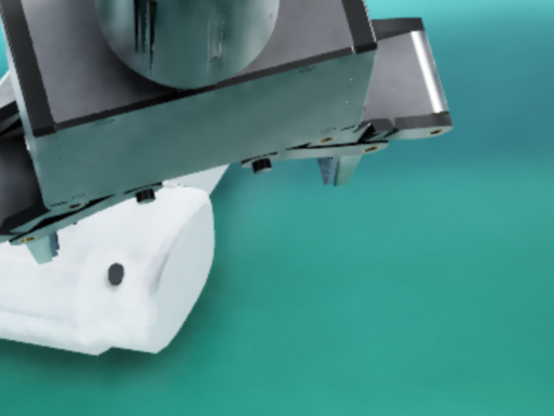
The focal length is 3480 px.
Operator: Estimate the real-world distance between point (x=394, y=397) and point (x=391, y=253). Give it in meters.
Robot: 0.08 metres
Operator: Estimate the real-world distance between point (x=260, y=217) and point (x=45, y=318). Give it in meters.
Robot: 0.11 metres
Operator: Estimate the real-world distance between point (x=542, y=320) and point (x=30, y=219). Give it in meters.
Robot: 0.34 metres
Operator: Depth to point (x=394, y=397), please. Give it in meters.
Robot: 1.27 metres
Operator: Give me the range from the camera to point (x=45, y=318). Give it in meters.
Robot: 1.27 metres
